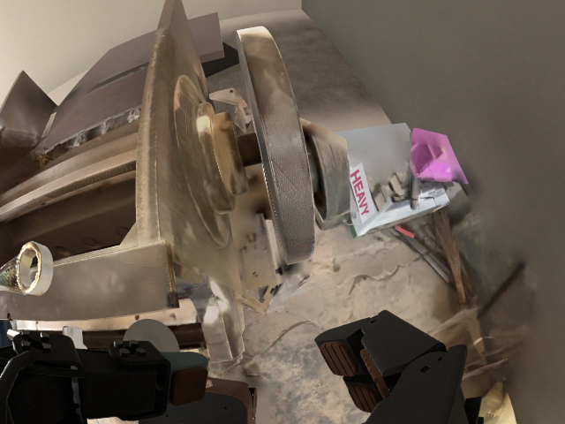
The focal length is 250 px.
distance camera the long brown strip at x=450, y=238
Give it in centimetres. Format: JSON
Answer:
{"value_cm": 112.0}
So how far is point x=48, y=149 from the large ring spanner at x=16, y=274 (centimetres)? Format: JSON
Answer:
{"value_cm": 70.9}
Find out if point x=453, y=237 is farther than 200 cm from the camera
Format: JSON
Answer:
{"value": false}
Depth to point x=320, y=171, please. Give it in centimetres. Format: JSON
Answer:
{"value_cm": 84.3}
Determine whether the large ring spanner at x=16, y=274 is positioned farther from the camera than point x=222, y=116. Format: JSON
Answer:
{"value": false}
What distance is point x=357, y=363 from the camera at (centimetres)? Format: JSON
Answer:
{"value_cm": 8.4}
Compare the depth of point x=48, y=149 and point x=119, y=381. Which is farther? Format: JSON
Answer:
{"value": "point x=48, y=149"}
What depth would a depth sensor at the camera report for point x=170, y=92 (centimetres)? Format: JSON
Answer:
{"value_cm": 31.6}
